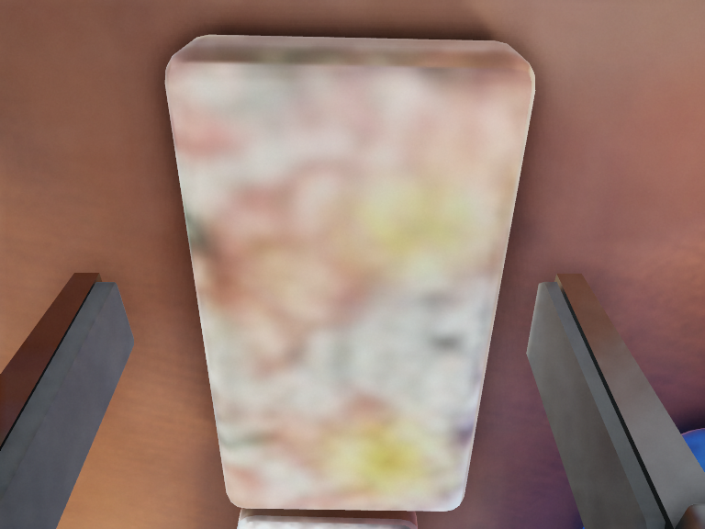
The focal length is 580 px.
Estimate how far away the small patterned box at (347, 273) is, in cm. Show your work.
True span ≈ 5.4 cm
Endpoints: (192, 271), (502, 275)
Apparent span = √((502 − 192)² + (275 − 271)²) = 310 px
Depth = focal length × true span ÷ apparent span = 580 × 5.4 ÷ 310 = 10.1 cm
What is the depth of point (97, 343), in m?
0.09
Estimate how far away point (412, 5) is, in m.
0.10
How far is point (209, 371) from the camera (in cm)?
11.6
